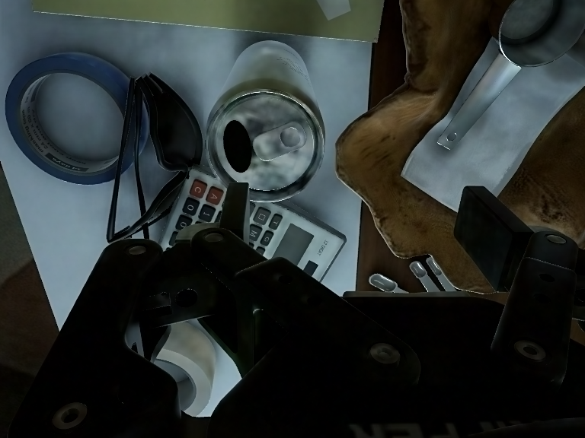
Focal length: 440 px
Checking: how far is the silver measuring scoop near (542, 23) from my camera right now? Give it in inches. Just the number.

11.8

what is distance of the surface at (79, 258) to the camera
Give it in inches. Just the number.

15.9

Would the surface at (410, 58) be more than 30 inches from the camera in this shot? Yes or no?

No

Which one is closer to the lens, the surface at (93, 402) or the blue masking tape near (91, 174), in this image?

surface at (93, 402)

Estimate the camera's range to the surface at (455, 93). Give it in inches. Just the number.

12.4

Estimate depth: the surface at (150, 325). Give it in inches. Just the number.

4.5

